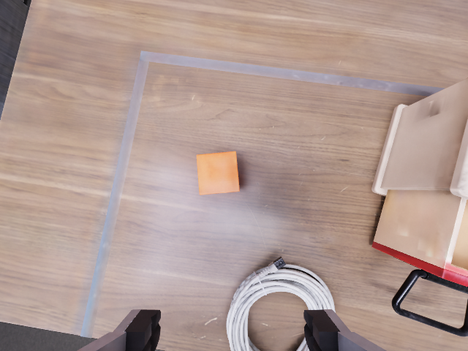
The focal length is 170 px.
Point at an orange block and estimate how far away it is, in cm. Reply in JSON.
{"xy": [224, 172], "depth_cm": 22.8}
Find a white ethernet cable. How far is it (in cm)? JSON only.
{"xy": [243, 298], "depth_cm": 24.8}
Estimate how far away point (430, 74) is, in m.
0.288
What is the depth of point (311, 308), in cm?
24.6
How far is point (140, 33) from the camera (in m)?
0.299
